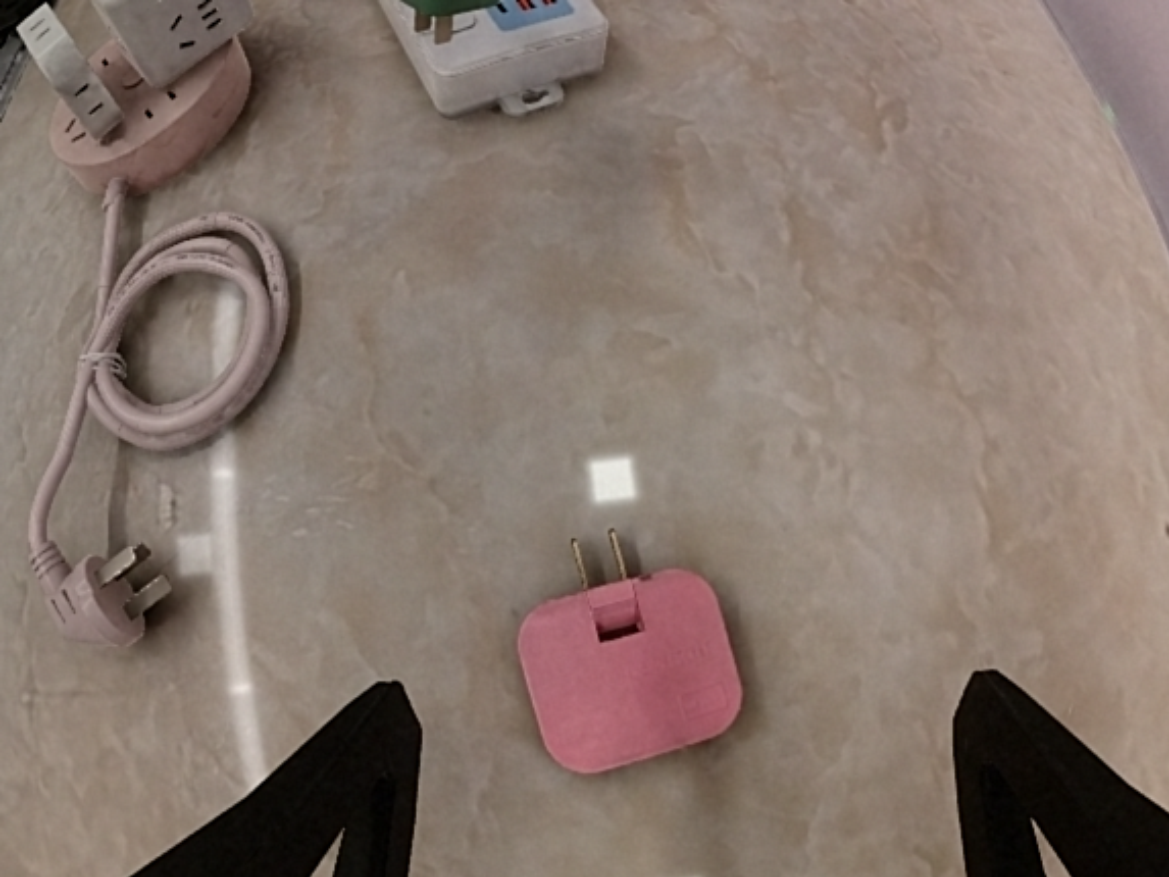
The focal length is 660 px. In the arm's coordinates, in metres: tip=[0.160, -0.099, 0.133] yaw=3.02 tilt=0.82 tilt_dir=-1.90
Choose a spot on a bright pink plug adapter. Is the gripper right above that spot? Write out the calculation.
Bright pink plug adapter: pixel (670, 686)
Spot straight below the gripper: (613, 667)
Error right in the image ≈ 0.017 m
Error up in the image ≈ -0.006 m
Image right, in the arm's axes = (cos(yaw), sin(yaw)) = (cos(3.02), sin(3.02)) = (-0.993, 0.121)
Image up, in the arm's axes = (-sin(yaw), cos(yaw)) = (-0.121, -0.993)
Move = error right × image right + error up × image up = 0.017 × (-0.993, 0.121) + (-0.006) × (-0.121, -0.993) = (-0.016, 0.008) m
New position = tip + move = (0.160, -0.099) + (-0.016, 0.008) = (0.144, -0.091) m
Length of the move = √((-0.016)² + 0.008²) = 0.018 m
Lined up (within 0.02 m)? 0.018 < 0.02, so yes
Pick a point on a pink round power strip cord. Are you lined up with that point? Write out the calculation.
Pink round power strip cord: pixel (117, 618)
Spot straight below the gripper: (613, 667)
Error right in the image ≈ -0.166 m
Error up in the image ≈ 0.009 m
Image right, in the arm's axes = (cos(yaw), sin(yaw)) = (cos(3.02), sin(3.02)) = (-0.993, 0.121)
Image up, in the arm's axes = (-sin(yaw), cos(yaw)) = (-0.121, -0.993)
Move = error right × image right + error up × image up = -0.166 × (-0.993, 0.121) + 0.009 × (-0.121, -0.993) = (0.164, -0.029) m
New position = tip + move = (0.160, -0.099) + (0.164, -0.029) = (0.324, -0.128) m
Length of the move = √(0.164² + (-0.029)²) = 0.167 m
Lined up (within 0.02 m)? 0.167 ≥ 0.02, so no
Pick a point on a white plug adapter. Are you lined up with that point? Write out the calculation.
White plug adapter: pixel (76, 80)
Spot straight below the gripper: (613, 667)
Error right in the image ≈ -0.216 m
Error up in the image ≈ 0.200 m
Image right, in the arm's axes = (cos(yaw), sin(yaw)) = (cos(3.02), sin(3.02)) = (-0.993, 0.121)
Image up, in the arm's axes = (-sin(yaw), cos(yaw)) = (-0.121, -0.993)
Move = error right × image right + error up × image up = -0.216 × (-0.993, 0.121) + 0.200 × (-0.121, -0.993) = (0.190, -0.225) m
New position = tip + move = (0.160, -0.099) + (0.190, -0.225) = (0.350, -0.324) m
Length of the move = √(0.190² + (-0.225)²) = 0.294 m
Lined up (within 0.02 m)? 0.294 ≥ 0.02, so no
